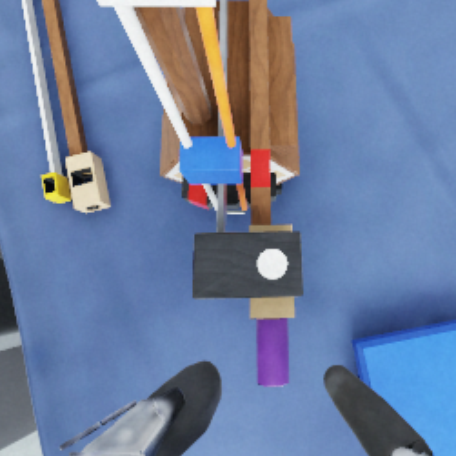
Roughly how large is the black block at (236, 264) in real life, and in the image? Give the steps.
Real size ≈ 4.0 cm
Edge pixels: (192, 266), (301, 263)
Size in pixels = √((301 - 192)² + (266 - 263)²) = 109 px
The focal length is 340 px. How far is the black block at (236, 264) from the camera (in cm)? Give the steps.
Distance from the camera = focal length × real size / size in pixels = 340 × 4.0 / 109 = 12.5 cm
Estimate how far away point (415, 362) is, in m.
0.203
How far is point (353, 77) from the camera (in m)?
0.272
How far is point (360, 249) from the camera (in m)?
0.244
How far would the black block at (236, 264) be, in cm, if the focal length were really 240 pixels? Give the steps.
Distance from the camera = focal length × real size / size in pixels = 240 × 4.0 / 109 = 8.8 cm
